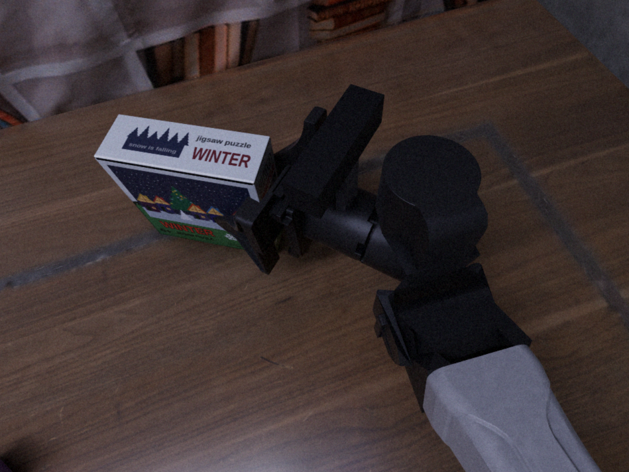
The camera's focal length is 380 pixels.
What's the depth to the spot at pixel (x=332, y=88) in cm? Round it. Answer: 58 centimetres
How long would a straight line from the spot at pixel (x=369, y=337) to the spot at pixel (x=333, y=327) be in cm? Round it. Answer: 4 centimetres
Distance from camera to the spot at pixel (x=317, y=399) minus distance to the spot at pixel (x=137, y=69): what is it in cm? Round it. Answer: -18 centimetres
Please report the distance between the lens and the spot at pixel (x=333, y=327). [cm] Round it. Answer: 42 centimetres
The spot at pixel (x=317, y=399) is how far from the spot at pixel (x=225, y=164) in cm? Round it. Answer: 25 centimetres
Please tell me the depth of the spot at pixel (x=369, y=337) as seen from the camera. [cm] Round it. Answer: 41 centimetres
